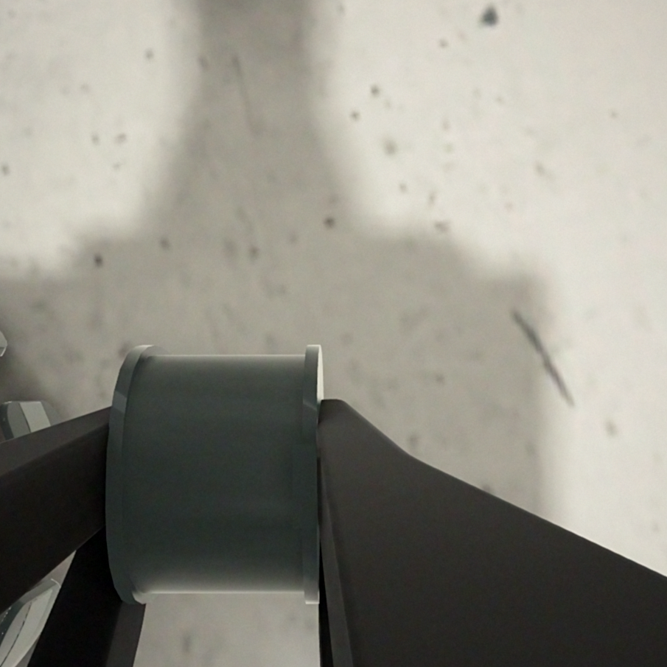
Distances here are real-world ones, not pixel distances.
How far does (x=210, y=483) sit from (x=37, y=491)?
0.019 meters

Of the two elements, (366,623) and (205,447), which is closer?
(366,623)

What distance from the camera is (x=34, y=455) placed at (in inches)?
2.53

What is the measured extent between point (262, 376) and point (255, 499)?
0.041 ft

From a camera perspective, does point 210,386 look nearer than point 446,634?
No

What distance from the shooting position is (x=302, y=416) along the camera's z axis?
0.079 metres

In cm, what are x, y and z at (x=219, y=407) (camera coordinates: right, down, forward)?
(-1.1, 0.7, 8.1)

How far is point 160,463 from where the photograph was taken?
0.079 metres

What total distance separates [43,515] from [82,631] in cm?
2.3

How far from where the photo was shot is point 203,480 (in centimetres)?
7.9

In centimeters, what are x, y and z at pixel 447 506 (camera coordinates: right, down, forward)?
(0.7, 1.0, 4.9)

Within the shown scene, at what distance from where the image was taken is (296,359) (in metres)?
0.088

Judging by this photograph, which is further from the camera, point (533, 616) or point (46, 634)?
point (46, 634)

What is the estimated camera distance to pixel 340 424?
0.079 metres

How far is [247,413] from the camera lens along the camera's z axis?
3.17 inches

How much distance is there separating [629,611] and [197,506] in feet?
0.169

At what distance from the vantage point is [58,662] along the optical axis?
3.12 inches

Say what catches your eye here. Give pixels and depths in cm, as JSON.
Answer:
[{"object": "coil", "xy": [175, 472], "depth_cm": 7.9}]
